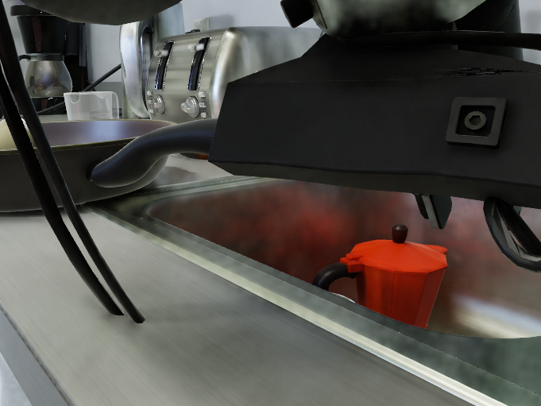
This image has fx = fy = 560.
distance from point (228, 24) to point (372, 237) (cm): 71.4
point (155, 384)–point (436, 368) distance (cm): 10.5
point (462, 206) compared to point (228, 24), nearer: point (462, 206)
